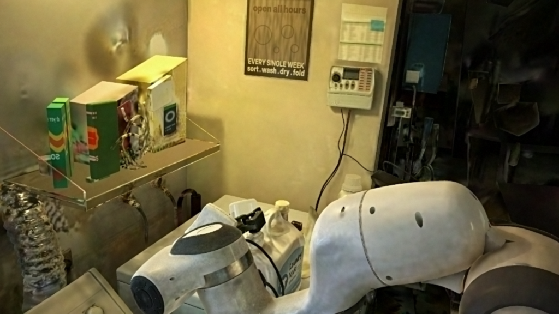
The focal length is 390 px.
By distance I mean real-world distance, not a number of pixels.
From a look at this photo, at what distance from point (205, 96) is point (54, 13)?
29.67 inches

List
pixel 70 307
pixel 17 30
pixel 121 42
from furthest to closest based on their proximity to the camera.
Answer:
pixel 121 42 > pixel 17 30 > pixel 70 307

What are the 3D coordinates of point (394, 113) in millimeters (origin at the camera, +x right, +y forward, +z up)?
(484, 1639, 184)

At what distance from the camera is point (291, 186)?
1.771m

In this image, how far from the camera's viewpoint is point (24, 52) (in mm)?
1065

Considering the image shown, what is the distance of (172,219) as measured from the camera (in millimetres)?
1889

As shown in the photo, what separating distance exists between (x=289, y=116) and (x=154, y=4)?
2.289ft

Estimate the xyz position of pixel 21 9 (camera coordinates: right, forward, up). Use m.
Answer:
(-0.686, 1.040, 0.392)

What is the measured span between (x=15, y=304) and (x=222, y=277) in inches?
38.47

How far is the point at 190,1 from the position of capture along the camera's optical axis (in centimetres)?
171.8

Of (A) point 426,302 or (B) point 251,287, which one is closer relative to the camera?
(B) point 251,287

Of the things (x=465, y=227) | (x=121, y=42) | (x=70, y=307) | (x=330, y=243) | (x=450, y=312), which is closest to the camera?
(x=465, y=227)

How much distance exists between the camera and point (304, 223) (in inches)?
61.25

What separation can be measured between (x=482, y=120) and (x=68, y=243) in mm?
1956

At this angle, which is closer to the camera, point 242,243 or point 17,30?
point 242,243

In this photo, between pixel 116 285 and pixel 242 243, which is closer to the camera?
pixel 242 243

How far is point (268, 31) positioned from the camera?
1.628 metres

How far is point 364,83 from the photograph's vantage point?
1.523 metres

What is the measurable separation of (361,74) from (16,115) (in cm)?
114.8

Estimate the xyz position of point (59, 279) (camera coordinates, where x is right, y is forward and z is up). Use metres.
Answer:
(-0.594, 1.055, -0.330)

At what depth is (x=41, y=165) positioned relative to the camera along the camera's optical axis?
1.103 m

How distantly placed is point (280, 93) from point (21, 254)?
1085 millimetres

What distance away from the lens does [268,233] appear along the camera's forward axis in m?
1.006
